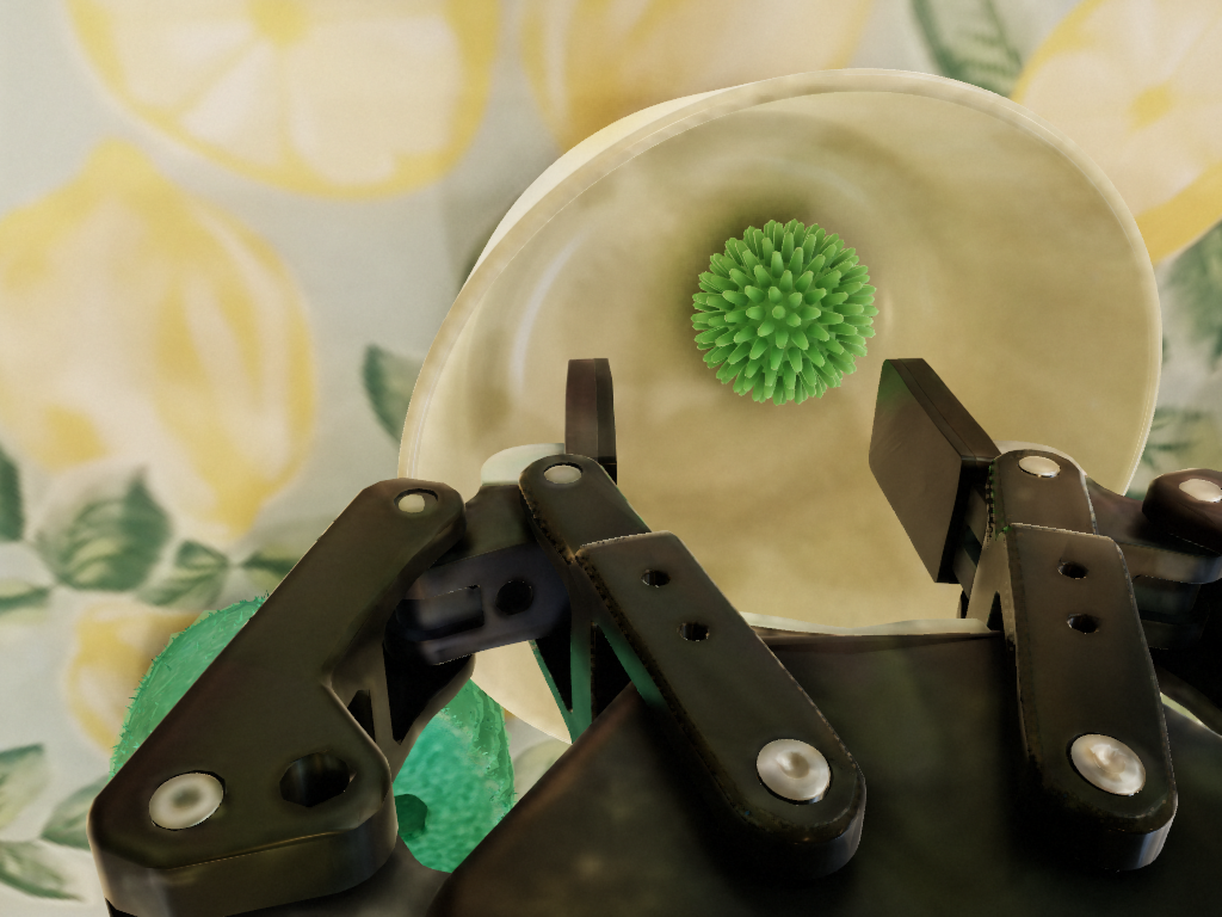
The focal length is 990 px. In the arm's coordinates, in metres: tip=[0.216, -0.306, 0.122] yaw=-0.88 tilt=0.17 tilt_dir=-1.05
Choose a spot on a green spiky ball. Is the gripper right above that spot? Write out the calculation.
Green spiky ball: at (809, 312)
Going straight down, the gripper lands at: (657, 291)
Gap right in the image ≈ 0.021 m
Gap up in the image ≈ 0.007 m (measured parallel to the ground, though from here the point appears below the landing spot)
Image right, in the arm's axes = (cos(yaw), sin(yaw)) = (cos(-0.88), sin(-0.88)) = (0.637, -0.771)
Image up, in the arm's axes = (-sin(yaw), cos(yaw)) = (0.771, 0.637)
Move = gap right · image right + gap up · image up = 0.021 · (0.637, -0.771) + 0.007 · (0.771, 0.637) = (0.019, -0.012) m
Goal = tip + move = (0.216, -0.306) + (0.019, -0.012) = (0.235, -0.318) m
Length of the move = √(0.019² + (-0.012)²) = 0.022 m
Lined up (within 0.02 m)? 0.022 ≥ 0.02, so no
